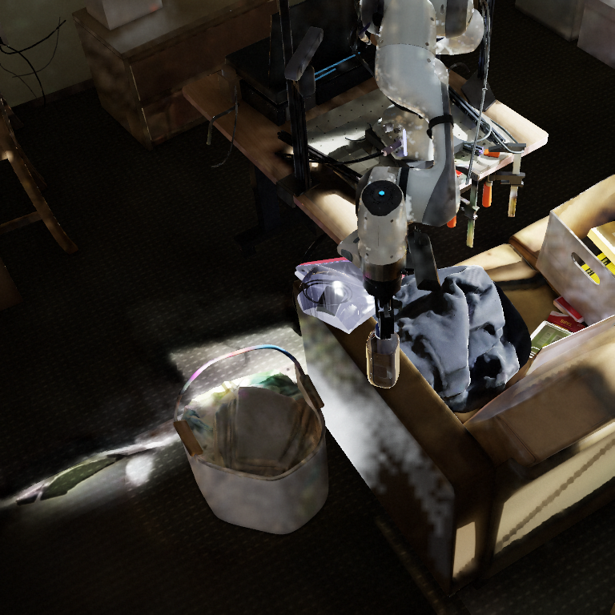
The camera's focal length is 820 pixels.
How far does the spot at pixel [374, 212] lie from the point of view of this shot? Report lengths in centimeters.
139 centimeters.
In terms of distance to the camera, which is greater: the bottle at [376, 350] or the basket at [227, 492]?
The basket.
Is the bar chair at [64, 241] less than 600 centimeters away from where the picture was taken? Return a boolean.
True
depth of the sofa back cushion at [583, 389]
Report lengths in centimeters.
156 centimeters.
How far is the spot at pixel [257, 63] from where the picture was taken? Report lengths in centimeters.
237 centimeters.
Give me the depth of the spot at pixel [568, 447]. Report lengths in centimeters.
156 centimeters.
